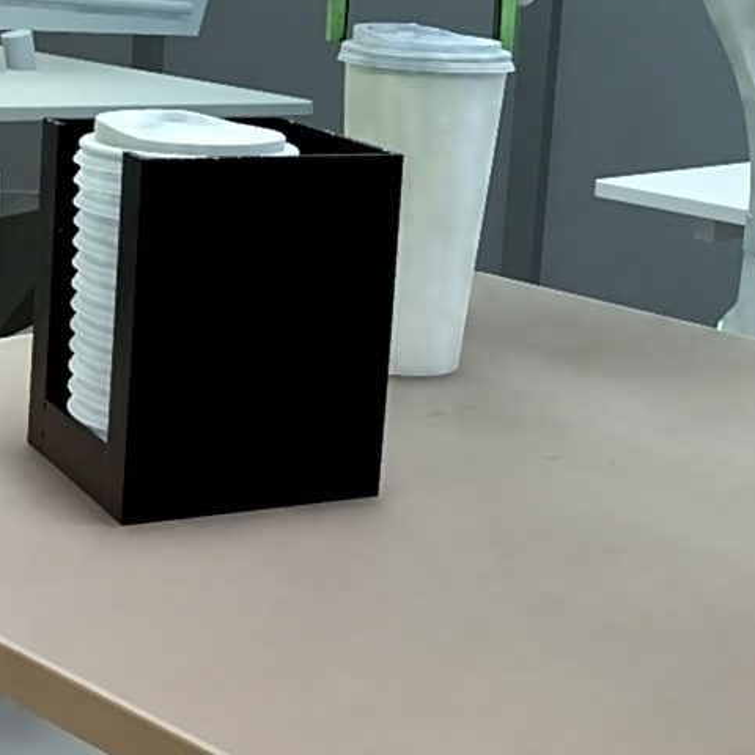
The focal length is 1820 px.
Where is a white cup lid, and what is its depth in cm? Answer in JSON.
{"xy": [403, 38], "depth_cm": 94.2}
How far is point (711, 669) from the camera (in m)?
0.597
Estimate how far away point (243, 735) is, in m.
0.525
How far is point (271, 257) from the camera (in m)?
0.701
